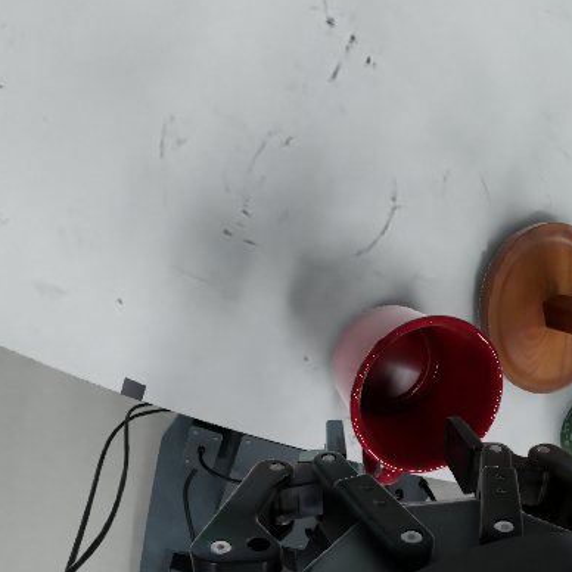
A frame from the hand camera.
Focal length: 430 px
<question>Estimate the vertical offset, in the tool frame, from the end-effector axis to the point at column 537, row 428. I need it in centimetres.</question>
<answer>Down: 7.3 centimetres</answer>
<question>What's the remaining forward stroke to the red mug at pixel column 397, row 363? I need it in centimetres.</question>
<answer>13.0 centimetres</answer>
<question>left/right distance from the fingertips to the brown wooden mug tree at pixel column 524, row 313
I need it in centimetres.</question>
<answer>Right: 13.3 centimetres</answer>
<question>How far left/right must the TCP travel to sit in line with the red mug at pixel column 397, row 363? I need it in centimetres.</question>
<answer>Right: 2.6 centimetres</answer>
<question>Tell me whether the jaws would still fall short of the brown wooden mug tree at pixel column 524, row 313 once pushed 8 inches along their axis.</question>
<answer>No</answer>
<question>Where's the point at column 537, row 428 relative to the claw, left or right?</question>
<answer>Right</answer>
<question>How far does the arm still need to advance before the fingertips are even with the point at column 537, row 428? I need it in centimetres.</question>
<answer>15.7 centimetres</answer>
